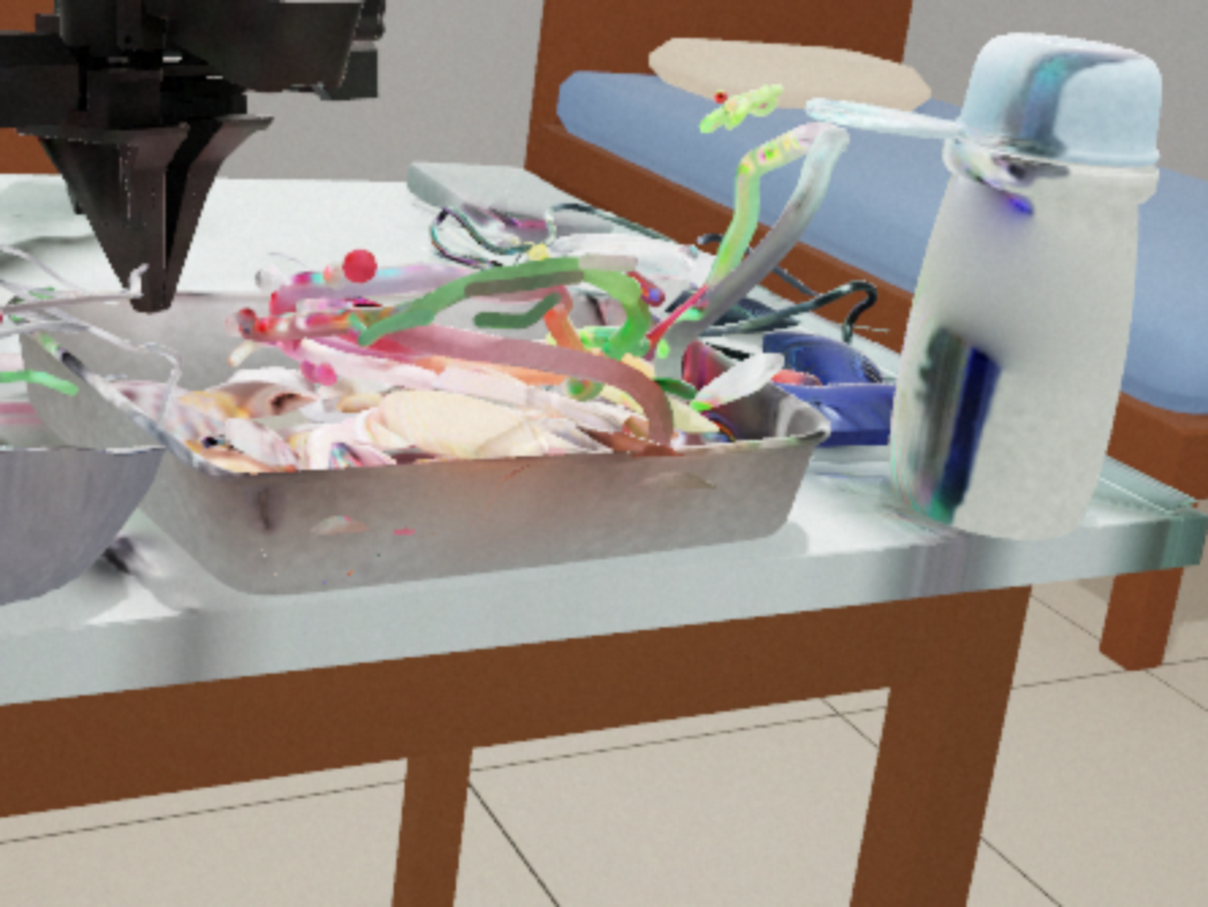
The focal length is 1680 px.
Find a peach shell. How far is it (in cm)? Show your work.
Pixel: (470, 416)
Edges: (377, 409), (547, 443)
Span in the image = √((547 − 377)² + (443 − 409)²) = 173 px
Real span ≈ 6.1 cm
Depth = focal length × real span ÷ span in the image = 1680 × 6.1 ÷ 173 = 59.2 cm
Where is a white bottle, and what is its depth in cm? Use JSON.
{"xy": [1011, 351], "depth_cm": 60.5}
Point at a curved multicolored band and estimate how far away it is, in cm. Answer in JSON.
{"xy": [737, 272], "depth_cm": 58.0}
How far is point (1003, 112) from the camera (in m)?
0.60
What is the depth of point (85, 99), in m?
0.56
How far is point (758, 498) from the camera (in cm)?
58.4
